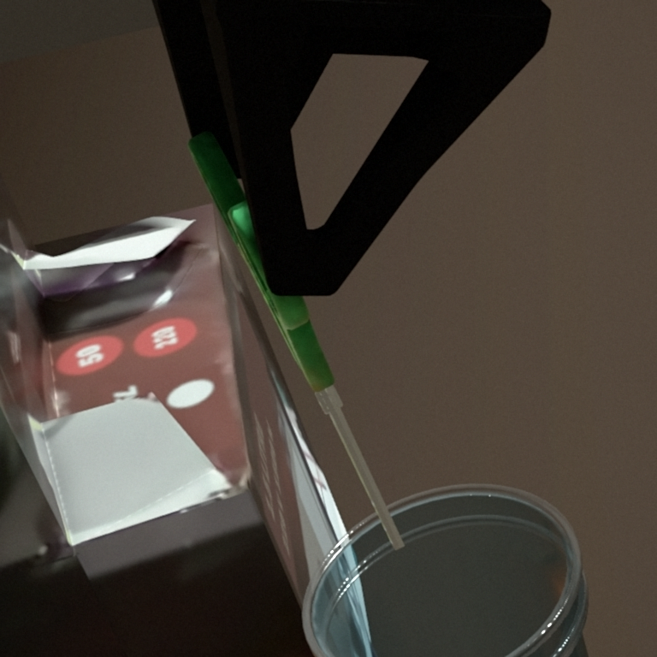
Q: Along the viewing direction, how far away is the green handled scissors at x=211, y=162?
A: 50 cm
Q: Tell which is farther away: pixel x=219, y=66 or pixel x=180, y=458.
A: pixel x=180, y=458
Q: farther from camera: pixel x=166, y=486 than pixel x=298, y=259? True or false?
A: true
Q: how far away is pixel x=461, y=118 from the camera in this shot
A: 46 cm
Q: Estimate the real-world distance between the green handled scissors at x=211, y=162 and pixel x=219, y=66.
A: 6 cm
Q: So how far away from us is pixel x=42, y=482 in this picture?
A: 86 cm
